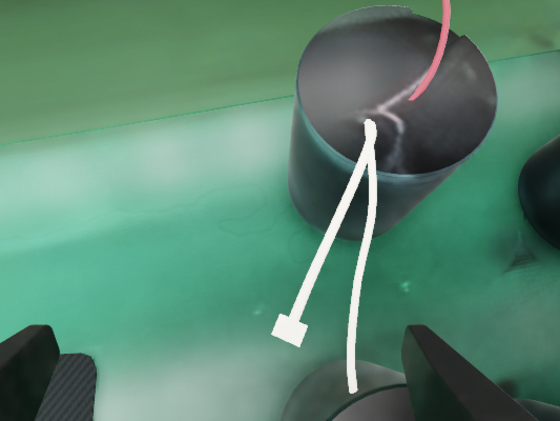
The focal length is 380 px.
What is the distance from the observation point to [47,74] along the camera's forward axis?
0.927 ft

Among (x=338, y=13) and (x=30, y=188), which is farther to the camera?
(x=338, y=13)

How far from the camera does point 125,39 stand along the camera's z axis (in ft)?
0.962

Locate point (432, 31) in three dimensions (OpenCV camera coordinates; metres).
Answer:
(0.060, -0.071, 0.150)

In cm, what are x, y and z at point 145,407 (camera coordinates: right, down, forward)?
(-7.0, 10.3, 19.7)

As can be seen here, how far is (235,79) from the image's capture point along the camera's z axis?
0.930ft

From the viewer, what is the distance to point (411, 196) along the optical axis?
0.152 metres

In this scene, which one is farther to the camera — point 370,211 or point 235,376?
point 235,376

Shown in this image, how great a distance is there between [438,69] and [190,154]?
15.4 cm

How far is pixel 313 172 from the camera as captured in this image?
0.528 feet

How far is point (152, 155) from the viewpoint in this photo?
24.2cm

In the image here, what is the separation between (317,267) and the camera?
117 millimetres

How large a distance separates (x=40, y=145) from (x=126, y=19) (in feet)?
0.417

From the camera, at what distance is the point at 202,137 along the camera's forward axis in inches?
9.68

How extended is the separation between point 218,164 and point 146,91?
9.2 cm

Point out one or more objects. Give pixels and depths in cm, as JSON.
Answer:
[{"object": "black cylinder", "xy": [364, 78], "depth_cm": 14.3}]

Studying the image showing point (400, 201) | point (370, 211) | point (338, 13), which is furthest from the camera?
point (338, 13)

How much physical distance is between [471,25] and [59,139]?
31.6 centimetres
